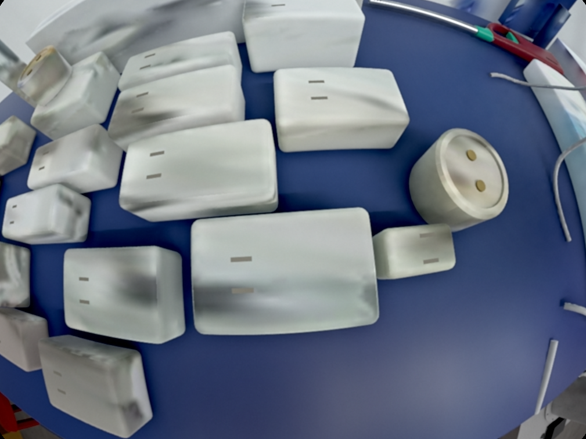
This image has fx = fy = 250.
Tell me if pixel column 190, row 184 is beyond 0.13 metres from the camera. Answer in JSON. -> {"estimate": false}
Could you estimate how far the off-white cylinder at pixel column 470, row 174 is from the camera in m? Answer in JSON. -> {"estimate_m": 0.08}
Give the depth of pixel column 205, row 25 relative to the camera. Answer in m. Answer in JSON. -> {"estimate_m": 0.12}
